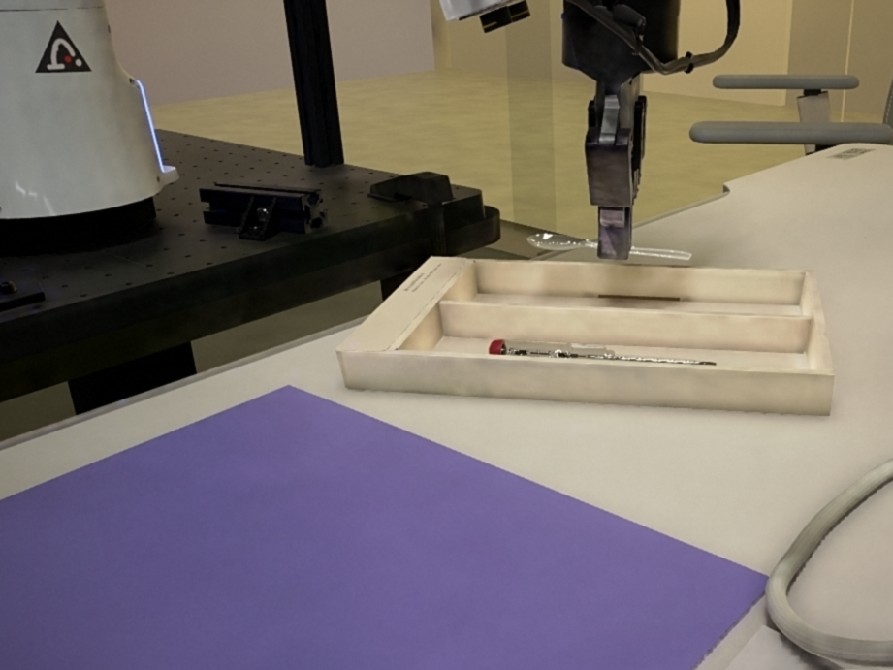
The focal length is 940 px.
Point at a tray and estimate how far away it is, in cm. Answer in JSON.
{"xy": [564, 299], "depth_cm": 70.9}
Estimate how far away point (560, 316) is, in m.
0.621
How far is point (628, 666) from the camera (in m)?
0.343
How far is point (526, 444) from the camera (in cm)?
50.4
